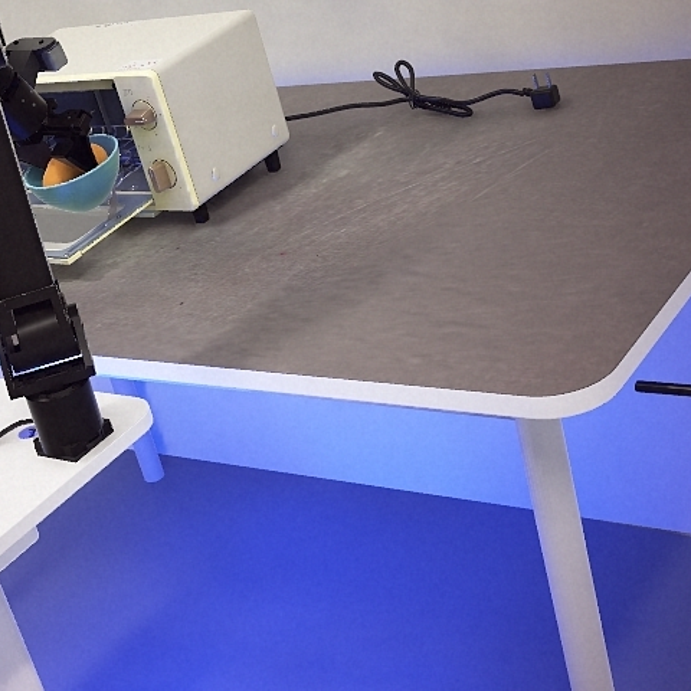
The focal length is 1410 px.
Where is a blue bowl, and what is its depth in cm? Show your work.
Position in the image: (81, 192)
Endpoints: (38, 199), (119, 157)
Apparent size = sqrt((119 - 38)^2 + (199 - 157)^2) = 91 px
True size ≈ 10.4 cm
Distance from the camera = focal length * true size / apparent size = 1410 * 10.4 / 91 = 161.1 cm
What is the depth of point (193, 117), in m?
1.673
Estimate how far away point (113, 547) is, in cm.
256.0
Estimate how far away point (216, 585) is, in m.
2.365
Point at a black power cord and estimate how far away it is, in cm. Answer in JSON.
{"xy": [547, 100], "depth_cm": 172.7}
